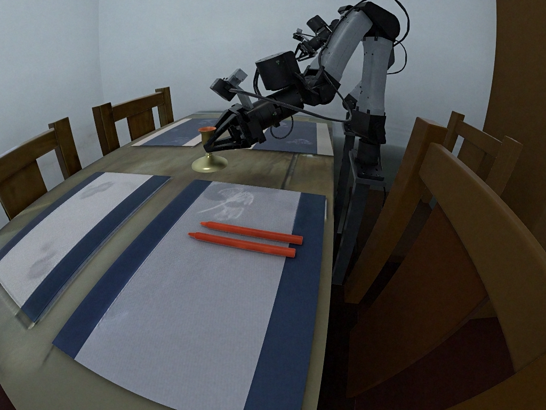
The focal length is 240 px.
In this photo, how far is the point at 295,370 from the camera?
0.189 metres

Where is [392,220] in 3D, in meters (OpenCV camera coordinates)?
(0.237, 0.030, 0.427)

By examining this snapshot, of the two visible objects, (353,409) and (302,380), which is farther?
(353,409)

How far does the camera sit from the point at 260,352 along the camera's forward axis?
0.206 m

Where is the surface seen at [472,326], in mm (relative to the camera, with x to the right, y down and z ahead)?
(1099, 672, 841)

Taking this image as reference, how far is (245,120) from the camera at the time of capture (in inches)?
16.13

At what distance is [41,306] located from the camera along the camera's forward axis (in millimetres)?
198

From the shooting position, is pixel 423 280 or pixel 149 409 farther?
pixel 423 280

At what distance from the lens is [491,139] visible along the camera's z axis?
0.564 metres

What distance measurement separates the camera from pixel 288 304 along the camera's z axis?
258 mm

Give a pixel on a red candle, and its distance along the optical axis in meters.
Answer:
[272, 236], 0.349 meters

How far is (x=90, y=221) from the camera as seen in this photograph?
375 mm

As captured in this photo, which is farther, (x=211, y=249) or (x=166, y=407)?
(x=211, y=249)

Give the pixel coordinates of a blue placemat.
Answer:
(189, 130)

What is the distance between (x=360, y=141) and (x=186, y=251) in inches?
19.61

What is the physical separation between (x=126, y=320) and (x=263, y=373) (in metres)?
0.172

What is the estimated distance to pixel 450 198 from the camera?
0.824ft

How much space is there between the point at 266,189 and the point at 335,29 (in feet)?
1.252

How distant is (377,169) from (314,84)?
0.944 ft

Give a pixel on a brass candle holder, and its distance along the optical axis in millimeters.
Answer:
(213, 162), 416 millimeters

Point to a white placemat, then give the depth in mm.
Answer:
[47,244], 305 mm
